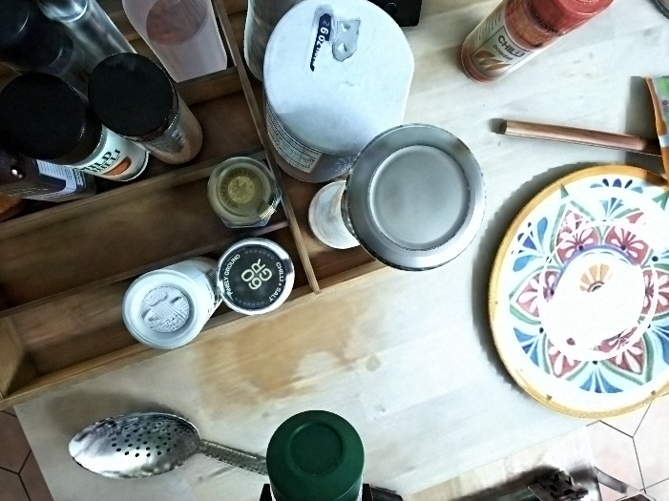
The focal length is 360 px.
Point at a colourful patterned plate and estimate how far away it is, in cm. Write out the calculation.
Pixel: (587, 319)
Edges: (546, 406), (661, 176)
Span in pixels = √((661 - 546)² + (406 - 176)²) = 257 px
Actual span ≈ 26.6 cm
Depth = focal length · actual span / span in pixels = 360 · 26.6 / 257 = 37.3 cm
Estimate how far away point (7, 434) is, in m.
1.20
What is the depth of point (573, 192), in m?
0.37
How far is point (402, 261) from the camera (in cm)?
16.0
